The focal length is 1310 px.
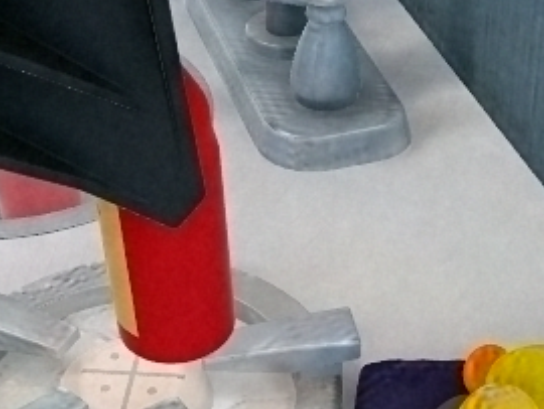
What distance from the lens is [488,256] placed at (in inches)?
18.42

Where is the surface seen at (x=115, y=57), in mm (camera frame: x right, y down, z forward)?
(-32, -30, 275)

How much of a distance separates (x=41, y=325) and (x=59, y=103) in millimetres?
148

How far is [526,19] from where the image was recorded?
19.64 inches

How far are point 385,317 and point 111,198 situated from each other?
0.558ft

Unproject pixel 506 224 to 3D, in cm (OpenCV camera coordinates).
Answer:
(8.6, 0.7, 48.3)

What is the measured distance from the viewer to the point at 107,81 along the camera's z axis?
278 millimetres

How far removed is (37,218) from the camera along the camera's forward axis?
19.38 inches

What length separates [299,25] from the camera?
0.557m

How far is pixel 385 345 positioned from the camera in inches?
17.00

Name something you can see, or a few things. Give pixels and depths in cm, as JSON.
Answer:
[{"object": "tap handle", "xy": [339, 71], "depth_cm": 51.3}]

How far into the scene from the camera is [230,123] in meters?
0.542

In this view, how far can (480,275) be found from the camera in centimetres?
46.0
